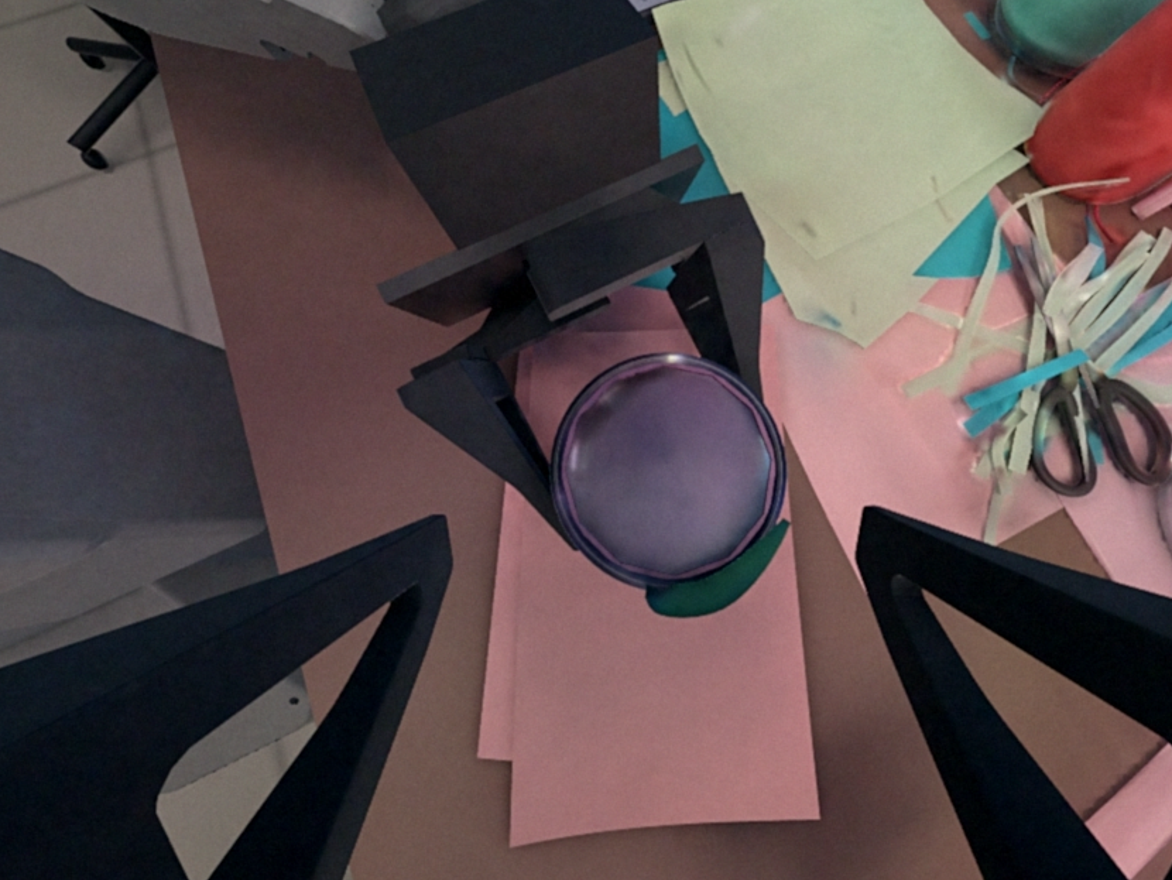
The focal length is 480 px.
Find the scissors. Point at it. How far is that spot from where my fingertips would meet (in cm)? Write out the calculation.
Where the fingertips would meet: pixel (652, 538), depth ≈ 10.4 cm
Scissors: pixel (1144, 478), depth ≈ 22.9 cm
Forward = object depth − fingertip depth = 22.9 − 10.4 = 12.5 cm
Right of the fingertips ≈ 23.7 cm
Down from the fingertips ≈ 1.4 cm
Distance = √(forward² + right² + down²) = √(12.5² + 23.7² + 1.4²) = 26.8 cm
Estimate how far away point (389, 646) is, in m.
0.086
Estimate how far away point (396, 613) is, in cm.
9.0
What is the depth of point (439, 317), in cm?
17.6
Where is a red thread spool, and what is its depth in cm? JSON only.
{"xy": [1127, 91], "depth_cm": 23.0}
